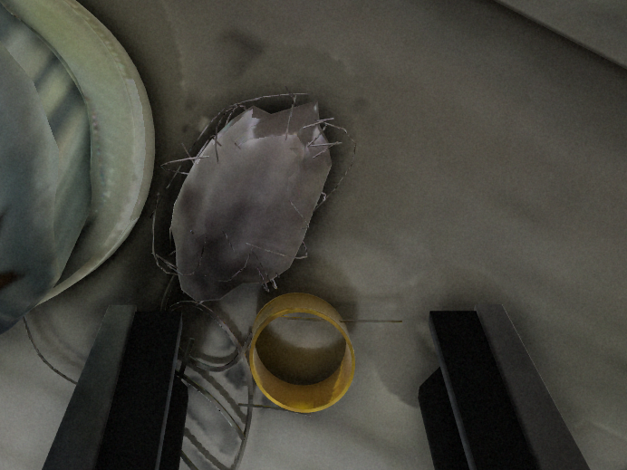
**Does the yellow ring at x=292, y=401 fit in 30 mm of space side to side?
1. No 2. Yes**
2. Yes

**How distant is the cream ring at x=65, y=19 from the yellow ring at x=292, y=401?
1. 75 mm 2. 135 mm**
1. 75 mm

